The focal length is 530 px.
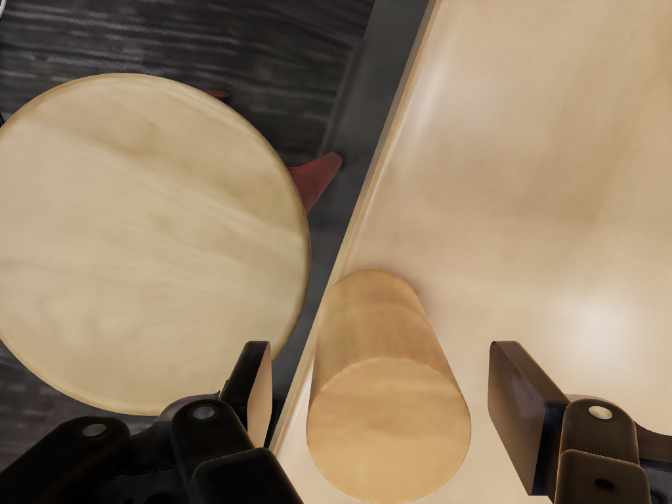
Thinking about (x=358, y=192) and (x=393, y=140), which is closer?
(x=393, y=140)

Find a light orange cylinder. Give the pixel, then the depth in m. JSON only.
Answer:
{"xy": [371, 336], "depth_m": 0.129}

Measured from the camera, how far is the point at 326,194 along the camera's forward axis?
3.865 ft

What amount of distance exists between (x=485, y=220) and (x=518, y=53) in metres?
0.057

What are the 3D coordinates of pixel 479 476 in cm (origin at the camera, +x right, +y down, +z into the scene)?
(5.7, 8.9, 20.9)

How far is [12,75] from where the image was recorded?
112.0cm

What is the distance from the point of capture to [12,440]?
4.315 feet

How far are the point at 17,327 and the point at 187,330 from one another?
16.9 centimetres

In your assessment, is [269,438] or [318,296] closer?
[269,438]

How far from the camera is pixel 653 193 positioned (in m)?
0.185

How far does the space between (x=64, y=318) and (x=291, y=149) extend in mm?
719

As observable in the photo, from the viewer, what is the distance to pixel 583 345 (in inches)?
7.78

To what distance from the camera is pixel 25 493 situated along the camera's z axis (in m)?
0.077

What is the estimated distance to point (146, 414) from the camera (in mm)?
543

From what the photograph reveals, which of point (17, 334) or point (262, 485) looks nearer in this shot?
point (262, 485)

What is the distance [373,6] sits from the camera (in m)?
1.091

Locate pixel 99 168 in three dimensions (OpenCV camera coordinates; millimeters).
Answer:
(-219, -77, 487)

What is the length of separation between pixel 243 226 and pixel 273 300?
78 mm
